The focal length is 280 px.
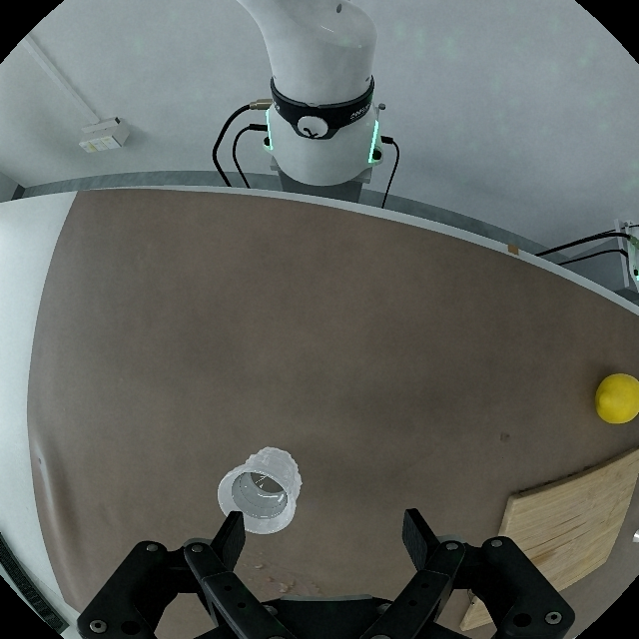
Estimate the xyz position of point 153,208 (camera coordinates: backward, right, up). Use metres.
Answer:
(-0.265, -0.190, 0.127)

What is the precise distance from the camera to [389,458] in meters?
0.23

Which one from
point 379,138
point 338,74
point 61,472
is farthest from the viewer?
point 379,138

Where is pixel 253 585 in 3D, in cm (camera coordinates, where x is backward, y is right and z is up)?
(-20.8, -7.4, -29.7)

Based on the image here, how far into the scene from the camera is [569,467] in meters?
0.22

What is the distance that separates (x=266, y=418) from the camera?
23.5 centimetres

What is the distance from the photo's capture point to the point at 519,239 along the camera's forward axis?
1044mm

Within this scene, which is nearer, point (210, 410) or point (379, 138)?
point (210, 410)

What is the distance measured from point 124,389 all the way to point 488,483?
0.39m

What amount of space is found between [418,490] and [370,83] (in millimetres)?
432

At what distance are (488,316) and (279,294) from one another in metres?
0.20

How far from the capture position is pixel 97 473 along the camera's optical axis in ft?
0.74

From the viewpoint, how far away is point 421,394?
0.24 meters

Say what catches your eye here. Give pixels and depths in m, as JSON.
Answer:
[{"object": "yellow lemon", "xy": [620, 396], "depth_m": 0.178}, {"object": "clear glass", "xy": [267, 507], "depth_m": 0.183}]

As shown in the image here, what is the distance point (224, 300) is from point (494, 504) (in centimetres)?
35.6

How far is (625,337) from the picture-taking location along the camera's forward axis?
23.8cm

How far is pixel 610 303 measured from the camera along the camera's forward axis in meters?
0.24

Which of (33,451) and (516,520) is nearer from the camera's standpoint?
(516,520)
